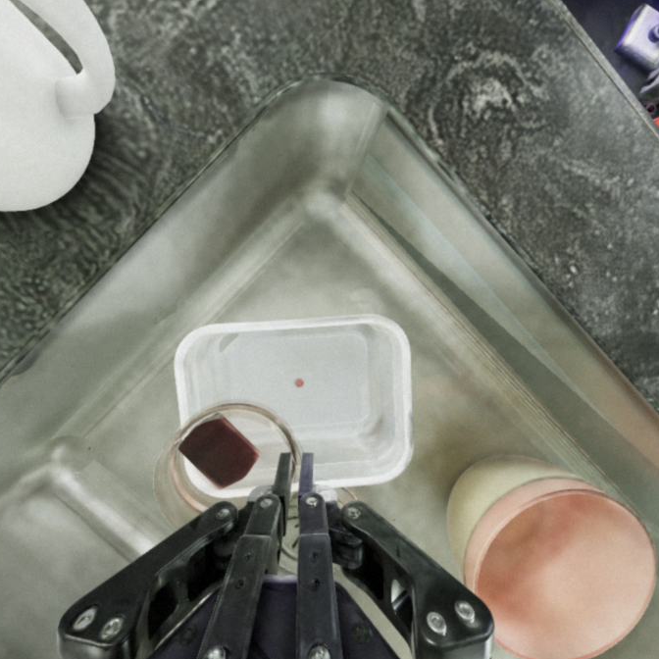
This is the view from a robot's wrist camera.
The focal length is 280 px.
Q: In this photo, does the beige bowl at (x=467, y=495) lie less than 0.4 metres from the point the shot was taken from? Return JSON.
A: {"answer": true}
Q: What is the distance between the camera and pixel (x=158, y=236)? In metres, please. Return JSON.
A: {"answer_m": 0.132}
